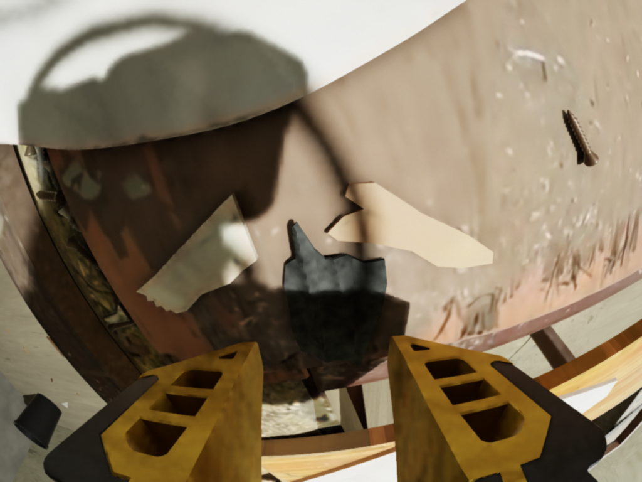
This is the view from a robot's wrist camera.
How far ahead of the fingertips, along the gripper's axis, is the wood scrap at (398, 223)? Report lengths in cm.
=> 0.6 centimeters
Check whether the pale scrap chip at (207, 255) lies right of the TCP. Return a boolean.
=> False
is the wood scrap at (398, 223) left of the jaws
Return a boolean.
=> False
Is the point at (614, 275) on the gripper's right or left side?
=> Right
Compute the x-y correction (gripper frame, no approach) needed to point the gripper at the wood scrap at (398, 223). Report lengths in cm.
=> 2.0 centimeters right / 4.0 centimeters up
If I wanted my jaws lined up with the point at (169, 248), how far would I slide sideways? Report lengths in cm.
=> 4.7 centimeters left
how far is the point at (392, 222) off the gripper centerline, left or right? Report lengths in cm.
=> 1.8 centimeters right
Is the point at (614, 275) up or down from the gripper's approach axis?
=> Up
